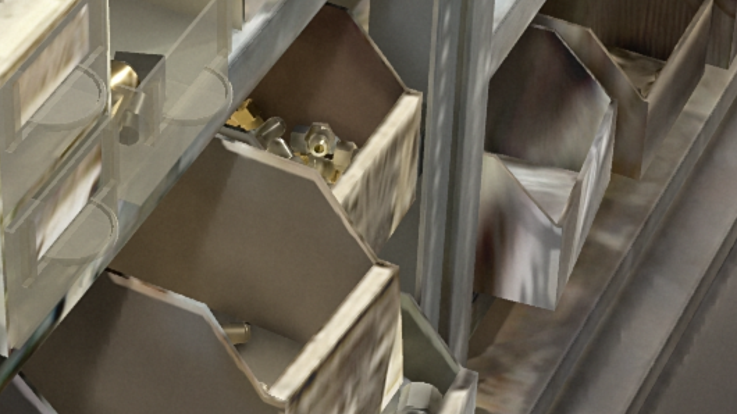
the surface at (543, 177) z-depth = 198 cm.
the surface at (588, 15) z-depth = 208 cm.
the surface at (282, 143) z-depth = 163 cm.
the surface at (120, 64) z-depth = 134 cm.
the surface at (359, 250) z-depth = 151 cm.
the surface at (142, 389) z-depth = 147 cm.
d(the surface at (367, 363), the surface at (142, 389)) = 11 cm.
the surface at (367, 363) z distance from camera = 151 cm.
